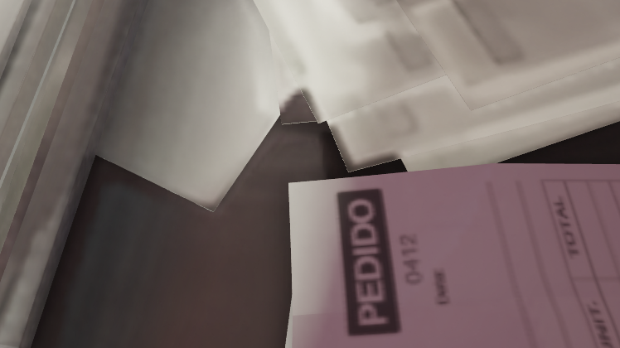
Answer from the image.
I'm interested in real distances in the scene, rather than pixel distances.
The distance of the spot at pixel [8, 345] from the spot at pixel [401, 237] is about 3.7in.
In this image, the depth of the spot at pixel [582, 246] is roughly 5.3in.
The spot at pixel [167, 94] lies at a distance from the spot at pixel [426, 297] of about 3.8in.
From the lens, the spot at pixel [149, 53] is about 7.2in away.
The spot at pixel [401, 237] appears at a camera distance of 5.4in.
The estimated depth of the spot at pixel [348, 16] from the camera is 7.0in.
